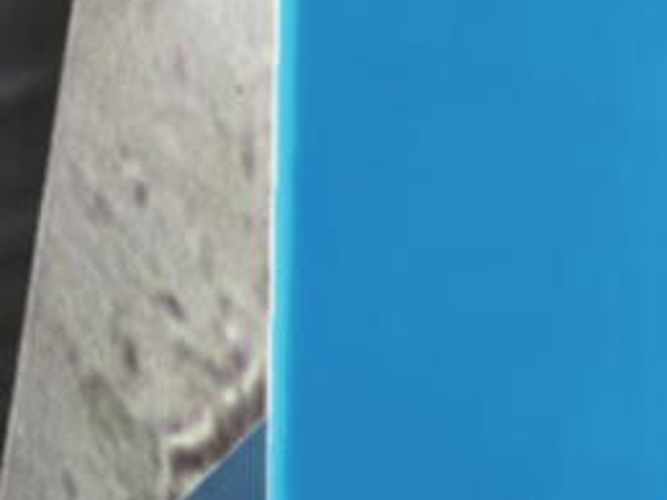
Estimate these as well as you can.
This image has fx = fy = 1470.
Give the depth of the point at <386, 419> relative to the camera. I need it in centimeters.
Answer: Roughly 5.7 cm
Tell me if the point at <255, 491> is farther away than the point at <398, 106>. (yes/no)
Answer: Yes
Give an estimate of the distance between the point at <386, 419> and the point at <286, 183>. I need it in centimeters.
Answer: Roughly 1.0 cm
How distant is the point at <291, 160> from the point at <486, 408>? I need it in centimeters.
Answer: Roughly 1.2 cm
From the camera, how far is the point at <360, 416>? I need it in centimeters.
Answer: Roughly 5.7 cm
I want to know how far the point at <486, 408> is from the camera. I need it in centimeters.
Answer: Roughly 5.7 cm
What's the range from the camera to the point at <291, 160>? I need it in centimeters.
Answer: Roughly 5.4 cm
